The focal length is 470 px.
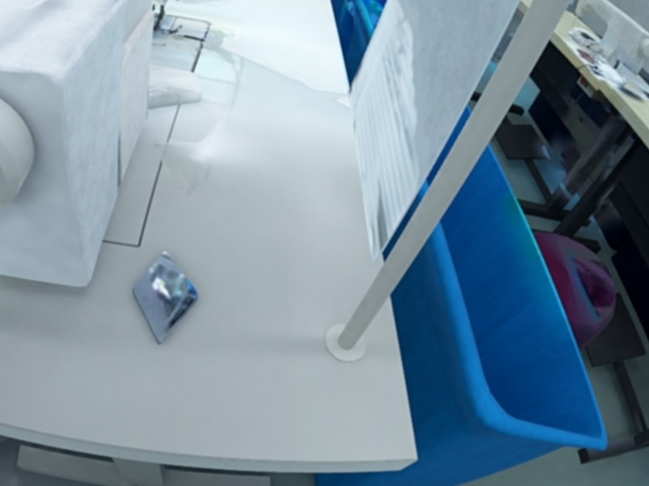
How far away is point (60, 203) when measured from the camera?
0.909 ft

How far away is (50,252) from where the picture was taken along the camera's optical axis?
12.34 inches

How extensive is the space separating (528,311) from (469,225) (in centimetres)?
29.5

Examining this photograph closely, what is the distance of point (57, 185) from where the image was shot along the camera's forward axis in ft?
0.87

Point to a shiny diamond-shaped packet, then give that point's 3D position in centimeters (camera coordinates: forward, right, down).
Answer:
(164, 278), at (39.0, -13.9, 3.2)

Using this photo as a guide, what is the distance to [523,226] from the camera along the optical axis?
0.88m

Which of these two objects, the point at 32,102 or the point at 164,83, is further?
the point at 164,83

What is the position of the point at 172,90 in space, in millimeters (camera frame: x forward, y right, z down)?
(551, -194, -193)

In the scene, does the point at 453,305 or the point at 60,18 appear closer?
the point at 60,18

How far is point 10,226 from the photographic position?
288 millimetres

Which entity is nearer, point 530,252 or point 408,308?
point 408,308

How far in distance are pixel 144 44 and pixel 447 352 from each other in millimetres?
438

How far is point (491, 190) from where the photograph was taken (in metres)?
0.99

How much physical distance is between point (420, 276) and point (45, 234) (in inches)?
17.19

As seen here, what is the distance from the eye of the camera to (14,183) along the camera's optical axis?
0.22m

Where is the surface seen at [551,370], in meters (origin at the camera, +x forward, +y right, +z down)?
(0.726, 0.392, 0.224)

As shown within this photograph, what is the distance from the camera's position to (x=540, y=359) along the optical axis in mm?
756

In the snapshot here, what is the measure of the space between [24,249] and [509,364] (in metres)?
0.82
